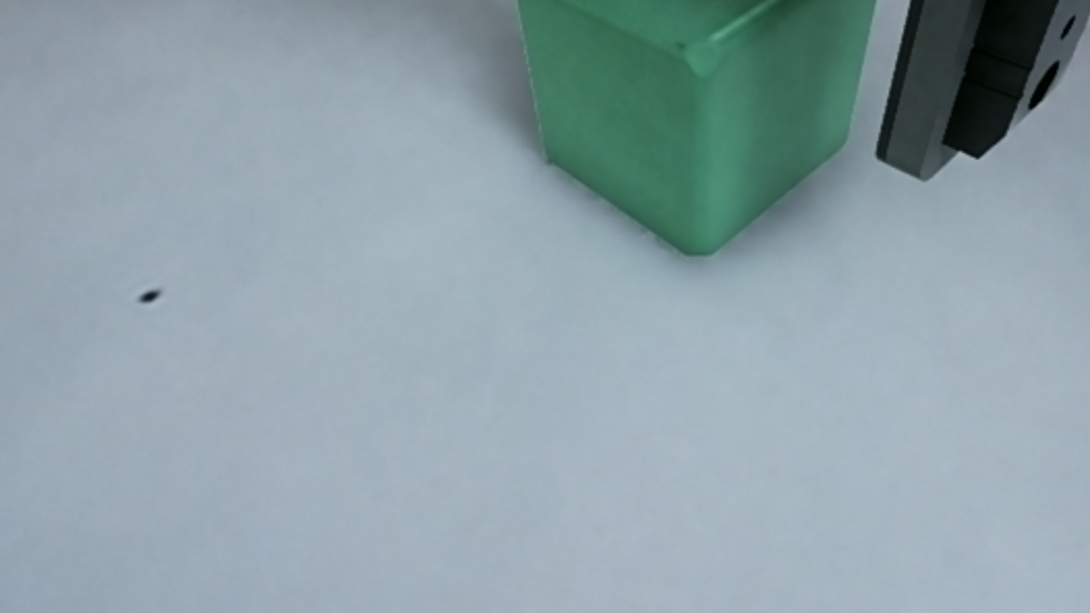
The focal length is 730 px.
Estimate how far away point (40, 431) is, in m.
0.132
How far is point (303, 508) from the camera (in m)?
0.116
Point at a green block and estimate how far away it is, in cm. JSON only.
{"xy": [713, 42], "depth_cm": 10.7}
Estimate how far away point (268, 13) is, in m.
0.232
